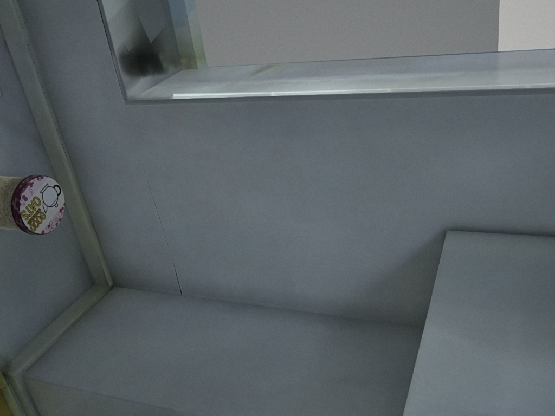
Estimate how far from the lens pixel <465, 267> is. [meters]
0.809 m

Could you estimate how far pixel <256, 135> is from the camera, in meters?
0.961 m

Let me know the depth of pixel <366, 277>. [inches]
39.8 in

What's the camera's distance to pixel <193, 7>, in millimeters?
1136 mm

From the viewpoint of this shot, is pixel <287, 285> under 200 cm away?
Yep

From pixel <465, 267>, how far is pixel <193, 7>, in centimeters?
73.8 cm

